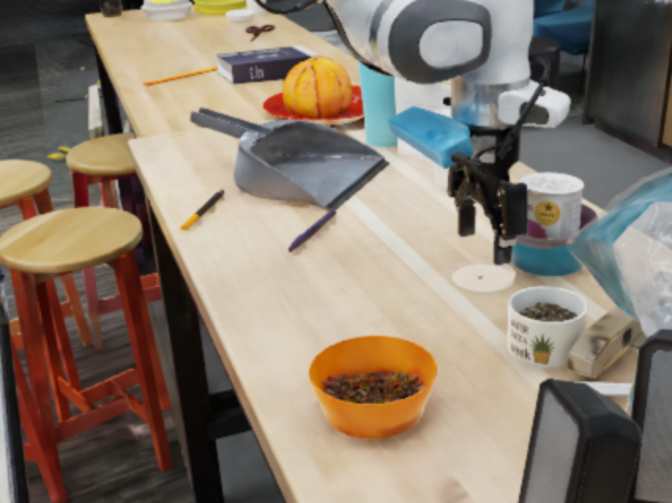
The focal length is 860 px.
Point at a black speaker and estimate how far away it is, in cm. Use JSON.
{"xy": [581, 440], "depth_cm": 52.0}
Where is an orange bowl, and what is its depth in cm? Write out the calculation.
Location: (388, 347)
Edge pixels: (312, 387), (431, 387)
Size in the image = 431 − 312 = 119 px
Actual size ≈ 10.8 cm
Distance from the camera = focal length × actual size / size in the image = 860 × 10.8 / 119 = 78.1 cm
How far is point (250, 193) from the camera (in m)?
1.34
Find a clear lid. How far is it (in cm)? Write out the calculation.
Location: (461, 278)
Edge pixels: (451, 275), (515, 275)
Size in the image = 515 − 451 = 64 px
Actual size ≈ 8.0 cm
Distance from the camera = focal length × actual size / size in the image = 860 × 8.0 / 64 = 107.5 cm
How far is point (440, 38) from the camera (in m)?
0.86
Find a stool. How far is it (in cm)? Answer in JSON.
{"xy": [65, 245], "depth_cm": 200.3}
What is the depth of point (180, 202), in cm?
133.6
